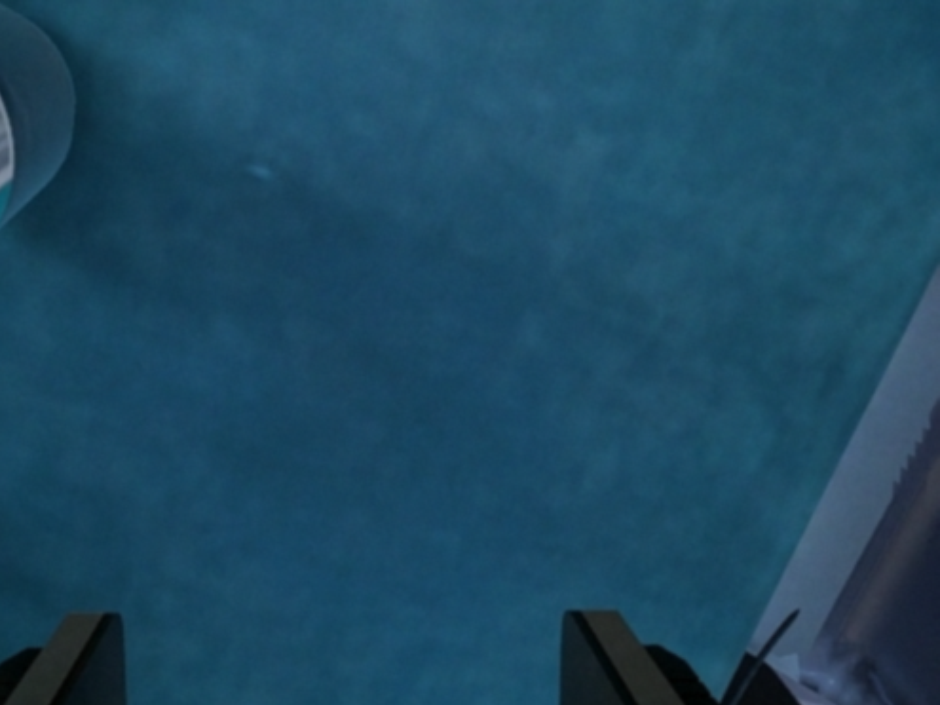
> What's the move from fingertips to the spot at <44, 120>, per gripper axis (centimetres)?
left by 7.3 cm / up by 8.5 cm / forward by 13.1 cm
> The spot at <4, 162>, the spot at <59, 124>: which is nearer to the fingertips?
the spot at <4, 162>
